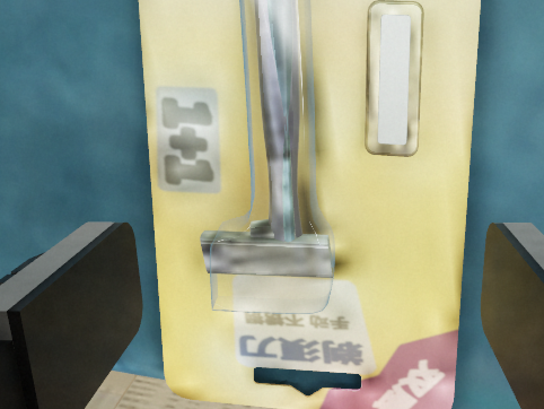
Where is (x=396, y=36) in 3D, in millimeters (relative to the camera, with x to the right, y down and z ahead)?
(34, -45, 149)

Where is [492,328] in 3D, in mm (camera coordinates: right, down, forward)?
(40, 22, 96)

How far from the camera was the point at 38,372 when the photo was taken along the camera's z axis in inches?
3.01

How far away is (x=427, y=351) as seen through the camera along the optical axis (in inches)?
7.00

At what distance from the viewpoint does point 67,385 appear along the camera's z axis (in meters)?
0.084

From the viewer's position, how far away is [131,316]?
0.352 ft

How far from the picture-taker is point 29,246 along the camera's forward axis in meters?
0.191

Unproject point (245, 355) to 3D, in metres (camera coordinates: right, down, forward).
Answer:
(-0.008, 0.050, 0.187)

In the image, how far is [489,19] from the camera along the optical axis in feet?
0.503

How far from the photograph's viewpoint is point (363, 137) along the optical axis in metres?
0.162

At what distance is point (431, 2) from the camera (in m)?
0.150

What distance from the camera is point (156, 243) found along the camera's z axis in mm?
180
